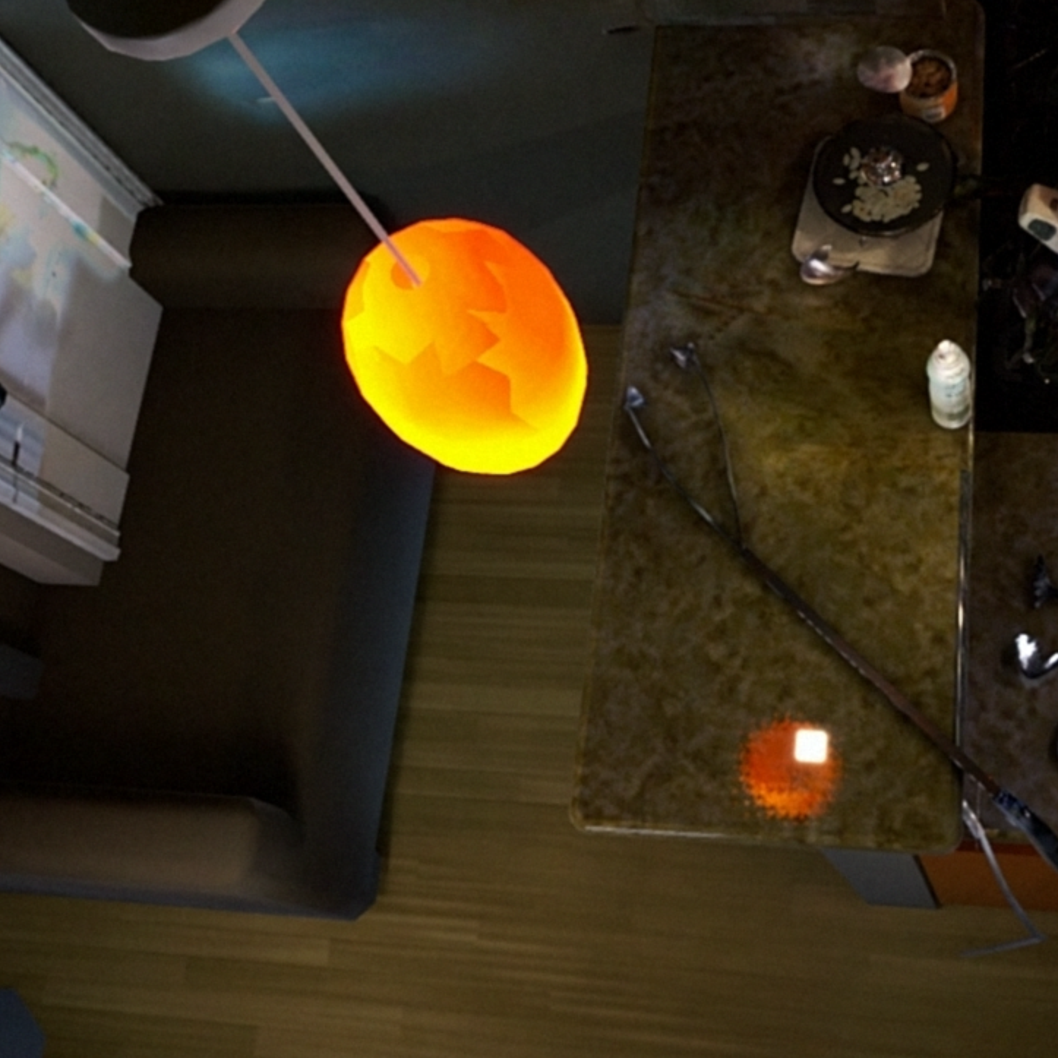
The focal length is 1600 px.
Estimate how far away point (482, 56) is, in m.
2.560
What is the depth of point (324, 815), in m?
2.840
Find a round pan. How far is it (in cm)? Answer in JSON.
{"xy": [875, 204], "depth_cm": 218.1}
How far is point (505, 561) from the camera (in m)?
3.334
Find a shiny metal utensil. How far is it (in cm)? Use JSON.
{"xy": [1029, 669], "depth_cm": 211.5}
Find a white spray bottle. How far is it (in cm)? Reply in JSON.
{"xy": [953, 391], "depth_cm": 199.8}
